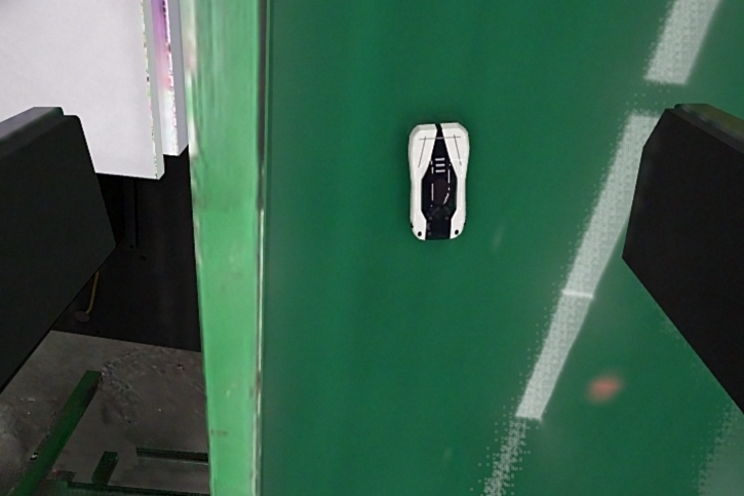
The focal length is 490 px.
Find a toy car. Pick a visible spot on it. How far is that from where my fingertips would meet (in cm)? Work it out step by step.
Where the fingertips would meet: pixel (360, 184), depth ~ 7.3 cm
Toy car: pixel (445, 153), depth ~ 26.4 cm
Forward = object depth - fingertip depth = 26.4 - 7.3 = 19.1 cm
Right of the fingertips ~ 5.0 cm
Down from the fingertips ~ -2.0 cm
Distance = sqrt(forward**2 + right**2 + down**2) = sqrt(19.1**2 + 5.0**2 + (-2.0)**2) = 19.8 cm
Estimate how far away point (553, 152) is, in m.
0.277
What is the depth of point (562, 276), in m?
0.317
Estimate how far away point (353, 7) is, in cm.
24.4
